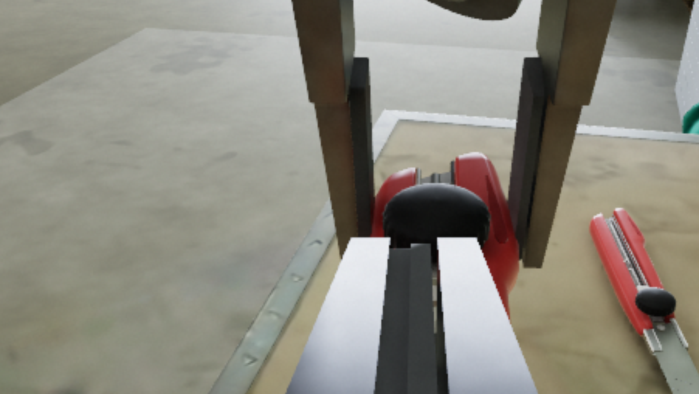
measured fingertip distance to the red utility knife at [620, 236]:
43 centimeters.
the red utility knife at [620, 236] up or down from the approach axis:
Down.
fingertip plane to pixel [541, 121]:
7 centimeters.
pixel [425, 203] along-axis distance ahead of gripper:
7 centimeters.
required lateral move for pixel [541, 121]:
Right.
